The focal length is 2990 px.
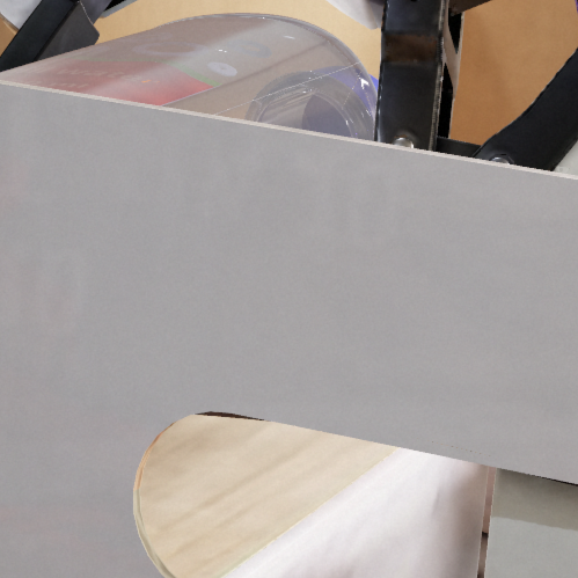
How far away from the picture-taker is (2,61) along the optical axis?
589mm

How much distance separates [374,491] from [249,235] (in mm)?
147

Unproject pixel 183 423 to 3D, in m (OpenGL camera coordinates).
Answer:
(-0.021, -0.027, -0.606)

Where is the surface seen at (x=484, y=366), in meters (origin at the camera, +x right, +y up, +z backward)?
(0.028, -0.011, -0.432)

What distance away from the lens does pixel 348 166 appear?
43.5cm

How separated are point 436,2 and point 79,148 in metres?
0.137

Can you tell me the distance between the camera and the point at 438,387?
43.5cm

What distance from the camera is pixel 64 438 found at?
18.15 inches

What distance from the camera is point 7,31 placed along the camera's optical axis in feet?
2.045

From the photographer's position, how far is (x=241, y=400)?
44.8cm

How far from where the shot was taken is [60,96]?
0.451m

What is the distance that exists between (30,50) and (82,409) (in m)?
0.146

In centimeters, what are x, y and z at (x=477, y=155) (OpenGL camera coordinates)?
(3.6, 2.5, -56.6)

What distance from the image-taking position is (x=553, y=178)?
1.386 feet

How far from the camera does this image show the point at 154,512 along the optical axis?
549 mm
